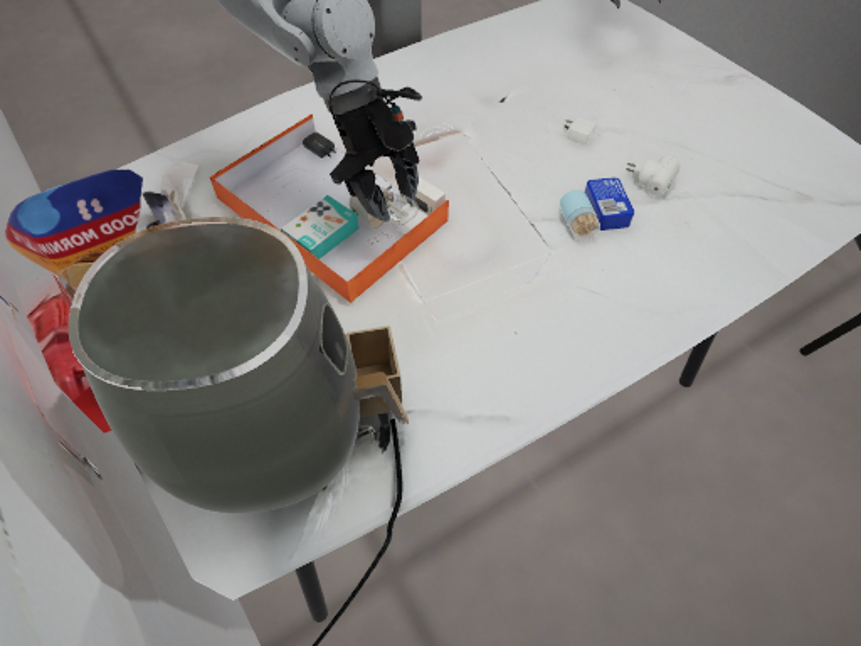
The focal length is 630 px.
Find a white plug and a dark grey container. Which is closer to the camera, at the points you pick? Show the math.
White plug: at (665, 169), depth ≈ 101.7 cm
Dark grey container: at (177, 381), depth ≈ 50.5 cm
Compare the depths: 50.5 < 101.7
Closer to the camera: dark grey container
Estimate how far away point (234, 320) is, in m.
0.541
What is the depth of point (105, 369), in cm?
51.5
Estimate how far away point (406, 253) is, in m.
0.956
